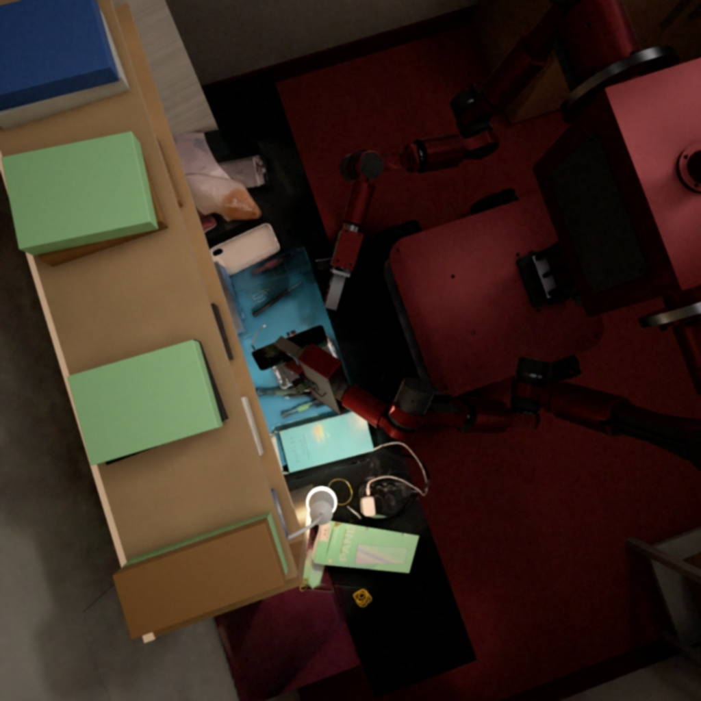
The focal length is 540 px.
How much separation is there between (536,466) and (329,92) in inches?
65.16

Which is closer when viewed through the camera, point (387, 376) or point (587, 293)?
point (587, 293)

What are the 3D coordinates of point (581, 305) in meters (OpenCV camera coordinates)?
(0.754, -0.146, 1.769)

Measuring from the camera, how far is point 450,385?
173.0 cm

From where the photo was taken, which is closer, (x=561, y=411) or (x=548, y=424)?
(x=561, y=411)

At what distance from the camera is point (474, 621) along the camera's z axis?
199.9 centimetres

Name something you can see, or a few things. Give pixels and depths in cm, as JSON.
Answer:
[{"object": "flat turquoise box", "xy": [303, 437], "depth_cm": 124.4}, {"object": "green black box", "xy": [132, 421], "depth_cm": 58.9}, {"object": "flat green box", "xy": [342, 543], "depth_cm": 123.3}, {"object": "white orange bag", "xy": [220, 193], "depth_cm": 127.3}]

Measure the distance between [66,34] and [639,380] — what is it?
2.115 meters

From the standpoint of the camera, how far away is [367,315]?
2.067 meters

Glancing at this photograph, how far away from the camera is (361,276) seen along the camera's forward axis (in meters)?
2.078

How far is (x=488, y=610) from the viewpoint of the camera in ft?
6.573

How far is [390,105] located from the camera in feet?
7.001

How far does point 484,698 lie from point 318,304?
163.9 cm

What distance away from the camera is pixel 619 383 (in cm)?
208.9

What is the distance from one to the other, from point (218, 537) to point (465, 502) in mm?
1592

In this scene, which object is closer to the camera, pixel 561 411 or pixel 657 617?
pixel 561 411

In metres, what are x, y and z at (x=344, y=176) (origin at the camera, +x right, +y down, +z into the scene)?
(-0.013, -0.376, 1.172)

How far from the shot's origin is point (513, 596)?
2011 mm
